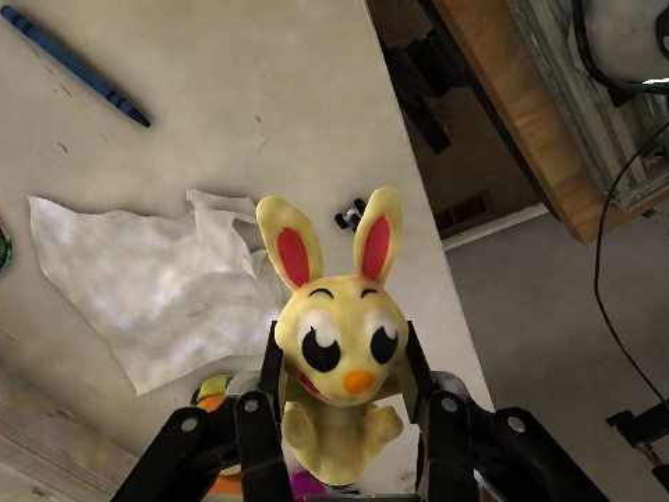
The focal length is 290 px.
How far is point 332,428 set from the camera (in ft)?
0.417

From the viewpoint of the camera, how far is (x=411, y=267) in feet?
0.819

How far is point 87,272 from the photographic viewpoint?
22.6 cm

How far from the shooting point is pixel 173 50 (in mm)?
168

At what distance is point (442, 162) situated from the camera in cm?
128.6

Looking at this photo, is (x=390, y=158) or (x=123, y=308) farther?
(x=123, y=308)

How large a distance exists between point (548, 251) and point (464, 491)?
1.339 m

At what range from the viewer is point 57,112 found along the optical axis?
0.588 feet

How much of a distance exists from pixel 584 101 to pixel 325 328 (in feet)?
1.497

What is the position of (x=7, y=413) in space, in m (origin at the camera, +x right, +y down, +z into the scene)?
(-0.324, 0.161, 0.274)

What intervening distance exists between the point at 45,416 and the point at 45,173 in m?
0.277

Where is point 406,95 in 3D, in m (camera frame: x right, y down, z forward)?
(0.250, -0.545, 1.051)

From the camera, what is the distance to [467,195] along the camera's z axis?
4.480 feet

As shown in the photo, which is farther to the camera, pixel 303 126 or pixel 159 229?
pixel 159 229

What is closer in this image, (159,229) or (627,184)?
(159,229)

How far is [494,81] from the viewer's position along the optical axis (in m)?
0.390

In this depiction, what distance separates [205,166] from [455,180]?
1309 millimetres
